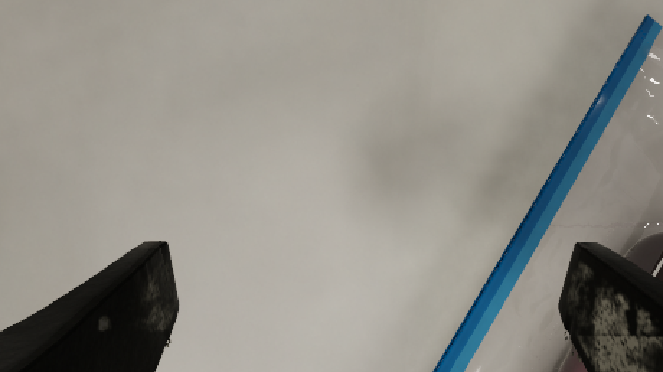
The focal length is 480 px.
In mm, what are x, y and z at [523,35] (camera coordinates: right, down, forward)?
(104, -81, 261)

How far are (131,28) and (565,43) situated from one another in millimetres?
223

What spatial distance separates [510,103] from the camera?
25.6 centimetres

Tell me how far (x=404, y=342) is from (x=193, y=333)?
0.332 ft

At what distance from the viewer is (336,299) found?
231 mm

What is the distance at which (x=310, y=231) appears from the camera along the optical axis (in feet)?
0.760

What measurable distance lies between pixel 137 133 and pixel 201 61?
4.4 centimetres

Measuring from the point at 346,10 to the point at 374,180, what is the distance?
3.38 inches

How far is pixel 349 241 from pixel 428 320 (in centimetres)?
5.7

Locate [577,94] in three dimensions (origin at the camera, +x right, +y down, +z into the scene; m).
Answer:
(0.135, -0.050, 0.264)

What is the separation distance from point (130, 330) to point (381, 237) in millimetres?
153

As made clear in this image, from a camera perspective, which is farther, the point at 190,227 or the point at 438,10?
the point at 438,10

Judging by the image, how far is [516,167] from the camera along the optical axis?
0.832 ft

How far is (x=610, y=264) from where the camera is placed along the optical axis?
0.101 metres

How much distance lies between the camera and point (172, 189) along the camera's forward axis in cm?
22.2

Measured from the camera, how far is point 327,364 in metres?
0.228

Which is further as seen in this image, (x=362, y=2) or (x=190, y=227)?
(x=362, y=2)

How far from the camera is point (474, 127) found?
0.251 metres

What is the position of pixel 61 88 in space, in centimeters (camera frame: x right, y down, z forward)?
(-11.9, -4.3, 21.8)

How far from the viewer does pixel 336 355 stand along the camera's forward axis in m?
0.229
